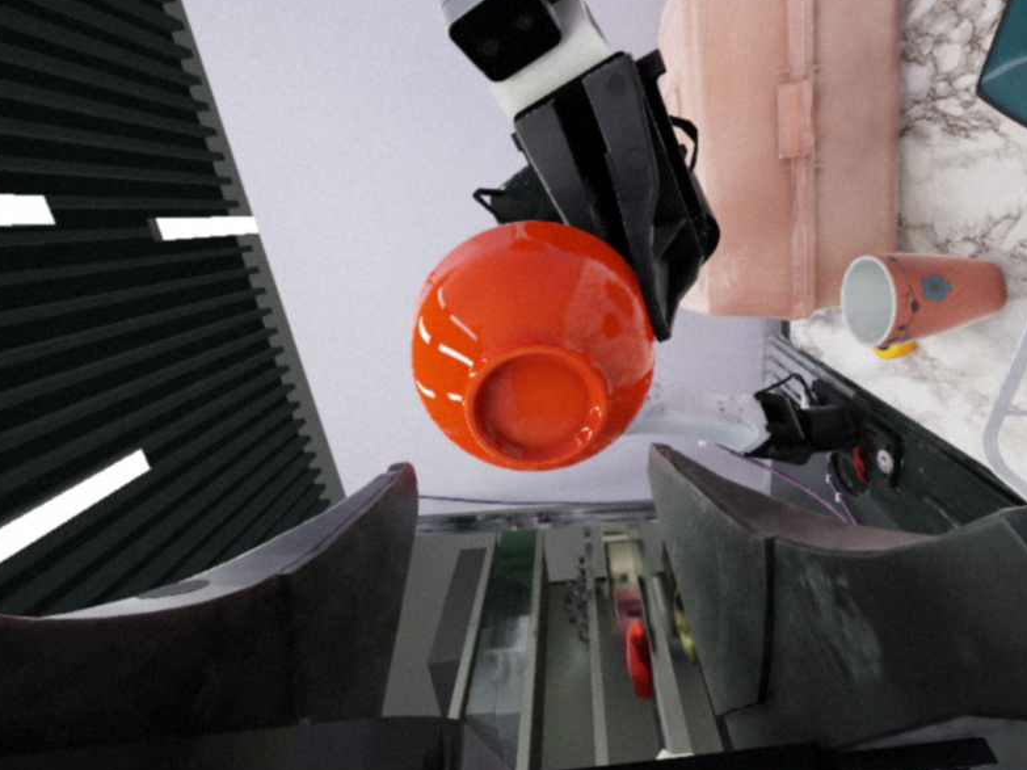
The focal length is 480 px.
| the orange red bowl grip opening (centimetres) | 9.5 |
